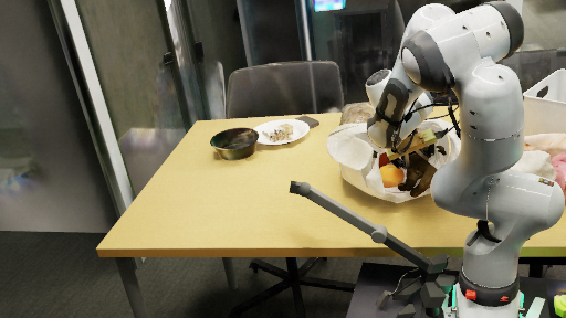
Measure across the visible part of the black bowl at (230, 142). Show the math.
Real span ~ 15.7 cm
Opposite edges: (213, 147), (257, 141)
Span in the image = sqrt((257 - 213)**2 + (147 - 141)**2) = 44 px
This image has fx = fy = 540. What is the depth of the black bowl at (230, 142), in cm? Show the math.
Depth = focal length * real span / span in the image = 540 * 15.7 / 44 = 192.7 cm
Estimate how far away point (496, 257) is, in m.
1.096
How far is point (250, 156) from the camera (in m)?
1.937
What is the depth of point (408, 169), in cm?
154.2
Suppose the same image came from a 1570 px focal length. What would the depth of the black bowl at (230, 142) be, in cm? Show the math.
Depth = focal length * real span / span in the image = 1570 * 15.7 / 44 = 560.2 cm
